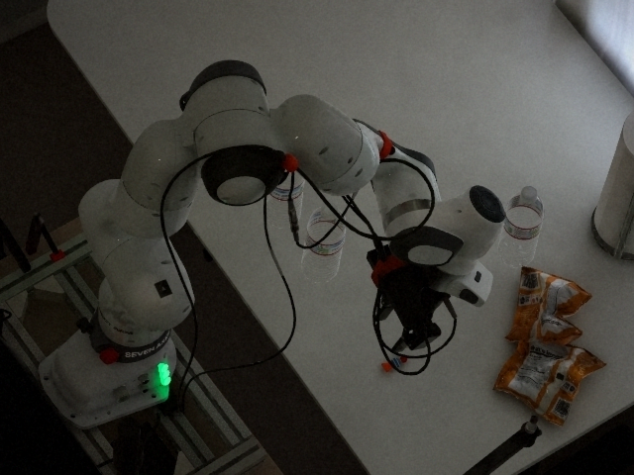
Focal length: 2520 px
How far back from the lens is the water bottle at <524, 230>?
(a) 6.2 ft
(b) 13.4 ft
b
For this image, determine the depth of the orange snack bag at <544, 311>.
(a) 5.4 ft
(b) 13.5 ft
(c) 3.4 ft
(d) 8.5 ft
b
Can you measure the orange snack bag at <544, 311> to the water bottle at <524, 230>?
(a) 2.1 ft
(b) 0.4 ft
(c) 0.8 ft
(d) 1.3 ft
b
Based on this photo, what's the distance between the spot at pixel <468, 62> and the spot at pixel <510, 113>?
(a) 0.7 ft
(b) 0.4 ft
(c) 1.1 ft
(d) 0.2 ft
b
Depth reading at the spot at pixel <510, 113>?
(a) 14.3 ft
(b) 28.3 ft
a
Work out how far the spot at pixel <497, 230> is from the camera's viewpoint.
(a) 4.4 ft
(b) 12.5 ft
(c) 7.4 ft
b
